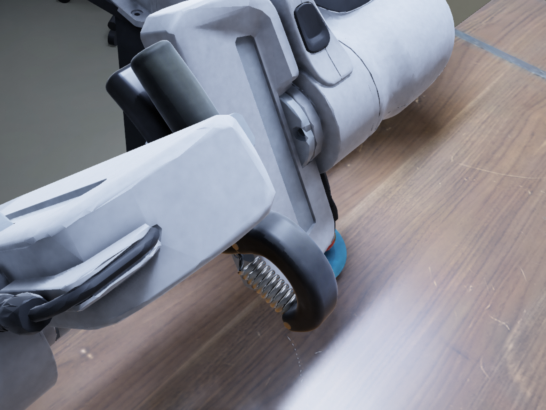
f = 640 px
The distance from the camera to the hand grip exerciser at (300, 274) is 29 cm.
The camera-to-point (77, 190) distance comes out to 23 cm.
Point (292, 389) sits 54 cm from the camera.
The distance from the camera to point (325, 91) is 41 cm.
